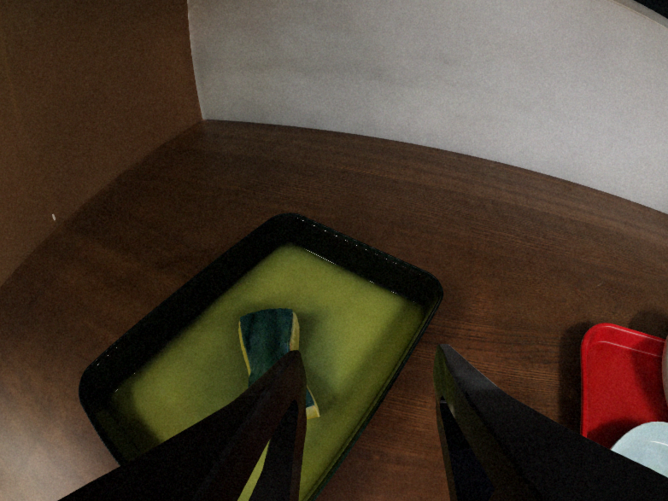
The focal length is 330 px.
Is it the point at (313, 389) or the point at (344, 96) that's farther from the camera? Answer in a sentence.
That's the point at (344, 96).

How far away from the viewer does the point at (278, 428) sit? Tell me briefly.
Around 0.081 metres.

I want the one farther from the camera, the point at (284, 19) or the point at (336, 225). Answer in a sentence.
The point at (284, 19) sits farther back.

